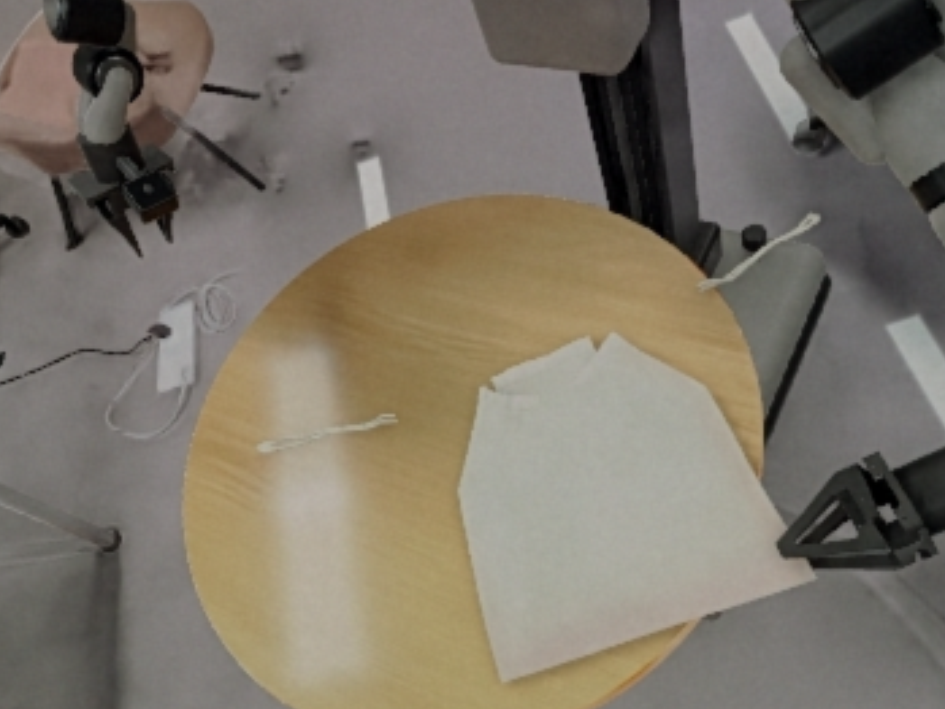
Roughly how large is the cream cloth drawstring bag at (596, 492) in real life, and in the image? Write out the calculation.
Real span ~ 25.7 cm
Edges: (466, 536), (739, 445)
Apparent span = sqrt((739 - 466)**2 + (536 - 445)**2) = 288 px
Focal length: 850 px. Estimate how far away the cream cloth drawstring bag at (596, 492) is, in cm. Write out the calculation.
Depth = focal length * real span / apparent span = 850 * 25.7 / 288 = 75.9 cm
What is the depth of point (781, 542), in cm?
68.1
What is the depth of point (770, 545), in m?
0.69
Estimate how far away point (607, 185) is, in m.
1.25
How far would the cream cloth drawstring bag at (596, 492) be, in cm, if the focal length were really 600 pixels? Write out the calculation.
Depth = focal length * real span / apparent span = 600 * 25.7 / 288 = 53.5 cm
